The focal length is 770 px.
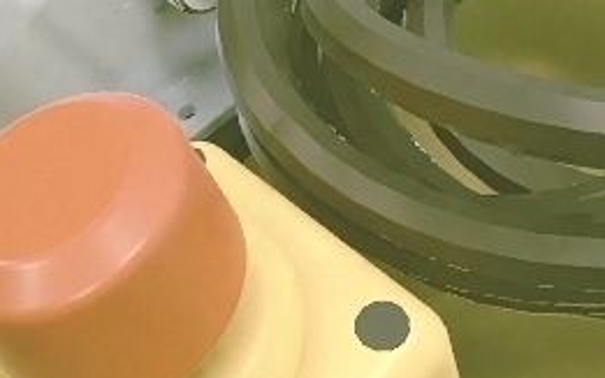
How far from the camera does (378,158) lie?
15.0 cm

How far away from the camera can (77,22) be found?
20.9 cm

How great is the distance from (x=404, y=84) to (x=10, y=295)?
7.1 cm

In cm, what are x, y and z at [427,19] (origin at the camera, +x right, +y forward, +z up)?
(3.1, 18.8, 4.2)

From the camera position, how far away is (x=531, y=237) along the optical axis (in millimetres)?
134

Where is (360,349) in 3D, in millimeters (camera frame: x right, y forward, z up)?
(9, 125, -26)

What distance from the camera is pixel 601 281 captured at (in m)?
0.134

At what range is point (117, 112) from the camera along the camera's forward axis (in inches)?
4.21

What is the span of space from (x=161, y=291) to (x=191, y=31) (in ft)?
0.502

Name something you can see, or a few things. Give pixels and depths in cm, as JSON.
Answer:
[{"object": "emergency stop button", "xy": [63, 270], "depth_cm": 9.2}]

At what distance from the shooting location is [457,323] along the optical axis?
0.189 m

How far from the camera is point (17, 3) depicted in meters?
0.199

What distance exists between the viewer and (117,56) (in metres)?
0.224
